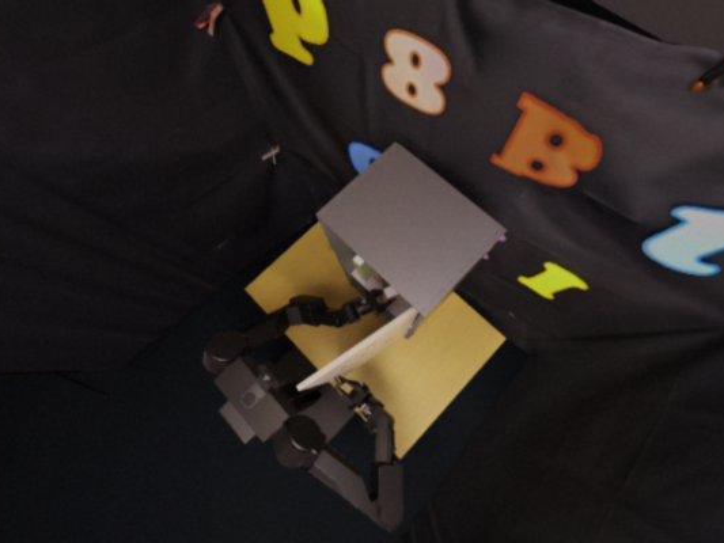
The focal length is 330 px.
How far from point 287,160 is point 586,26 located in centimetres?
168.3

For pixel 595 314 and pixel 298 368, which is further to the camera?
pixel 298 368

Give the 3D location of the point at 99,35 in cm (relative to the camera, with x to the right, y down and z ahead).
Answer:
(-79.1, -71.3, 102.2)

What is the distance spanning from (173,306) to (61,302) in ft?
2.376

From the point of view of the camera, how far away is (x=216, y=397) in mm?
2443

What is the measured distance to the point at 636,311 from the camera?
114.7 cm

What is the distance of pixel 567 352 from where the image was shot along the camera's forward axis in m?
1.735

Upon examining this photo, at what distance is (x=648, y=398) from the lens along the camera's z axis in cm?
101.7

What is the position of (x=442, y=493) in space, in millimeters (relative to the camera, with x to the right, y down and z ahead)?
(509, 1399, 2032)

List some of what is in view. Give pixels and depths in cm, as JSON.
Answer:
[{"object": "grey cabinet", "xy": [414, 245], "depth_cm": 84.5}]

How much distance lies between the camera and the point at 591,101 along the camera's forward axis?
632 millimetres

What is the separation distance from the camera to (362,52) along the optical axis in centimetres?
92.4

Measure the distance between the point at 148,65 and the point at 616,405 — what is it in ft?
6.693

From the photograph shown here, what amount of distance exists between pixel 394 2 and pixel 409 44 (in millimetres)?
90

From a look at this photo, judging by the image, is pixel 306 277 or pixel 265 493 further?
pixel 265 493

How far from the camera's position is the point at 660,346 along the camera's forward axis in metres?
1.106

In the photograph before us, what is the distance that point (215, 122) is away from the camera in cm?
149.3

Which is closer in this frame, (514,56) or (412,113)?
(514,56)
